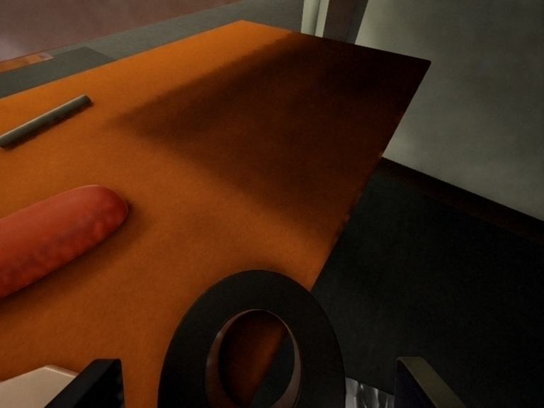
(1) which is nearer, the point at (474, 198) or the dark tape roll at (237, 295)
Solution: the dark tape roll at (237, 295)
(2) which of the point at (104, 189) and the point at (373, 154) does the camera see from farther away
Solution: the point at (373, 154)
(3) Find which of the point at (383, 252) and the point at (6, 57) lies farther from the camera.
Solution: the point at (383, 252)
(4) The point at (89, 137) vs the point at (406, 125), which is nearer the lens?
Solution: the point at (89, 137)
